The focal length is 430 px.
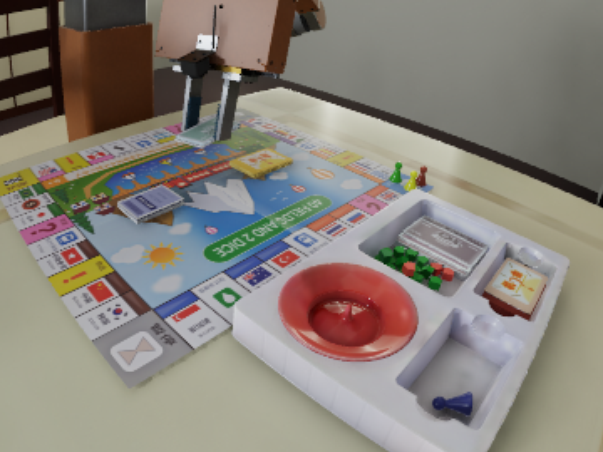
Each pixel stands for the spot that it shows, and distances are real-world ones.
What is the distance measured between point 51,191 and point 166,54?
21.1 cm

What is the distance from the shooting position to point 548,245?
454mm

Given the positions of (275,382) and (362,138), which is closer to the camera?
(275,382)

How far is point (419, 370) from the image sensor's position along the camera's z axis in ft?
0.945

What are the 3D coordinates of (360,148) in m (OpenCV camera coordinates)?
(0.090, -0.117, 0.638)

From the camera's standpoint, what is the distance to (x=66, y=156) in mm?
522

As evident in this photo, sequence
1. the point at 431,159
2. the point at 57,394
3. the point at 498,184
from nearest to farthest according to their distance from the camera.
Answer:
the point at 57,394, the point at 498,184, the point at 431,159

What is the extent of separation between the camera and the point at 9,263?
33.7 cm

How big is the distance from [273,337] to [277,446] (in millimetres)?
72

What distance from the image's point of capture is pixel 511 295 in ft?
1.137

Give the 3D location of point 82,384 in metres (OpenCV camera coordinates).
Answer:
(-0.147, 0.109, 0.253)

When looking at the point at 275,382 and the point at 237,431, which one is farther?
the point at 275,382

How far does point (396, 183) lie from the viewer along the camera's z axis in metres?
0.545

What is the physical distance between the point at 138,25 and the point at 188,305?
1.758 feet

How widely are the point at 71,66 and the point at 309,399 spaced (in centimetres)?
66.9

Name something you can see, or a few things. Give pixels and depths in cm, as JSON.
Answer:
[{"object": "white plastic tray", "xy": [444, 367], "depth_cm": 29.6}, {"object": "dark blue pawn", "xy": [466, 402], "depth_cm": 25.3}, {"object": "red round plastic dish", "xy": [382, 315], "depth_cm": 31.8}]

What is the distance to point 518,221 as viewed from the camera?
49.5 centimetres

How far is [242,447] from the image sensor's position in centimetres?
23.5
